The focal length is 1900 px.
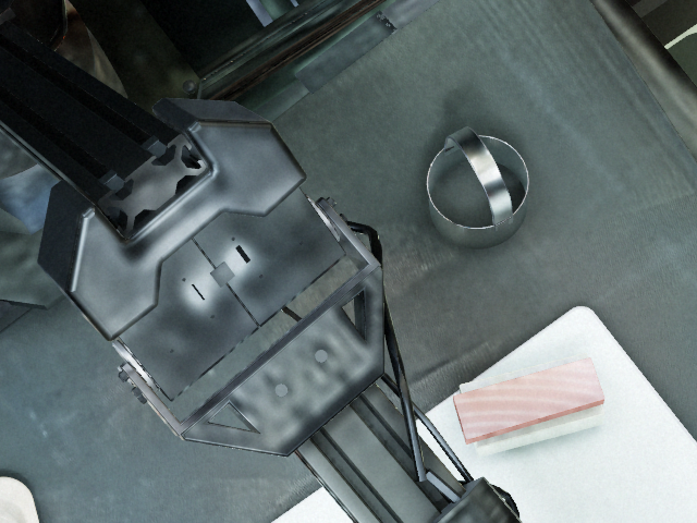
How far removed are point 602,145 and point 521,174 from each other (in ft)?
0.173

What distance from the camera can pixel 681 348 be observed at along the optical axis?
1.040 meters

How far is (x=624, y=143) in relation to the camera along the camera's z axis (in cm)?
108.1

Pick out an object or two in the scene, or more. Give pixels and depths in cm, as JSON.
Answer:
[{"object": "round metal cookie cutter", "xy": [489, 177], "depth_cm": 100.7}, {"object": "rectangular block", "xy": [542, 397], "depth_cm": 99.5}]

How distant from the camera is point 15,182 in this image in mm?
1001

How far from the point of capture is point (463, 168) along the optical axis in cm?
108.4

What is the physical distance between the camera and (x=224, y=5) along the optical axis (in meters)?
1.131

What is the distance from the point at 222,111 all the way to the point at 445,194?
384mm

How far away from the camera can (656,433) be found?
1.019 metres

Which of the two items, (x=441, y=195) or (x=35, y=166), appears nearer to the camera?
(x=35, y=166)

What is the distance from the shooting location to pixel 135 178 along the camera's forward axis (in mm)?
689

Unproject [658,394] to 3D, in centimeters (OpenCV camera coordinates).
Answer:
(16.7, 7.2, 102.7)

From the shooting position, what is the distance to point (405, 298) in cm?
106.2

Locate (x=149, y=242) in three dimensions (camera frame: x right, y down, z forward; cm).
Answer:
(-7.2, -0.7, 69.3)

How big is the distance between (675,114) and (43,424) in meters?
0.398

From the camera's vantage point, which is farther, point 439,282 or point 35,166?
point 439,282

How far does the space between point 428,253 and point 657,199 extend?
0.132 metres

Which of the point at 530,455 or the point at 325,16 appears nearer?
the point at 530,455
